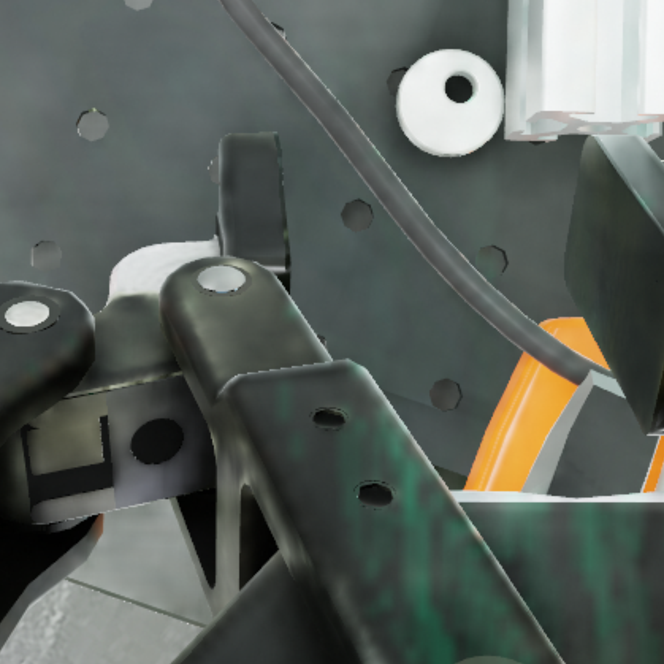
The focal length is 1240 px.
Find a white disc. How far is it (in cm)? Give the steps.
Position in the image: (444, 138)
Edges: (396, 103), (503, 103)
Span in pixels = 503 − 396 = 107 px
Real span ≈ 1.9 cm
Distance from the camera = focal length × real span ÷ span in pixels = 1240 × 1.9 ÷ 107 = 22.0 cm
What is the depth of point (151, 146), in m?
0.225
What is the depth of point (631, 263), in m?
0.141
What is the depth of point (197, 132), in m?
0.224
